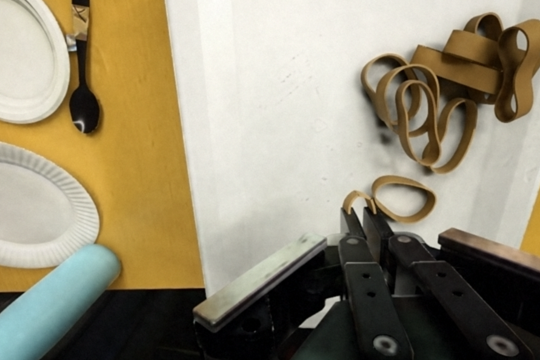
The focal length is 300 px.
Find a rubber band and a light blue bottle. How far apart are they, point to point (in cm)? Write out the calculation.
Rubber band: pixel (489, 57), depth ≈ 17.9 cm
Light blue bottle: pixel (73, 286), depth ≈ 38.1 cm
Offset in the image plane ≈ 43.7 cm
Depth offset = 38.1 − 17.9 = 20.2 cm
Straight-line distance = √(offset in the image plane² + depth offset²) = √(43.7² + 20.2²) = 48.1 cm
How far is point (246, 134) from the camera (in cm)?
22.8
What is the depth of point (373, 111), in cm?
21.6
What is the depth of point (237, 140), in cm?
23.0
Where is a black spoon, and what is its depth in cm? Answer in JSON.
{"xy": [83, 114], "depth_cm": 38.6}
